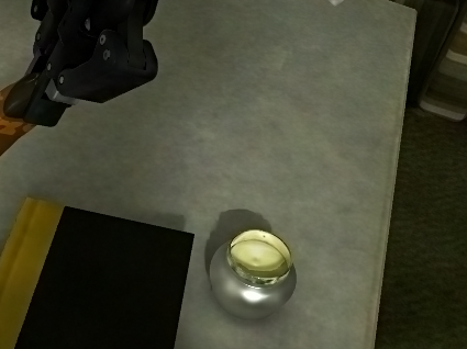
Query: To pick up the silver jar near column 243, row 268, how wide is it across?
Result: 0.084 m.
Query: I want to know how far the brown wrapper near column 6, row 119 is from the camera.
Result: 0.472 m.
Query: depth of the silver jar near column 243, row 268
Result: 0.738 m.
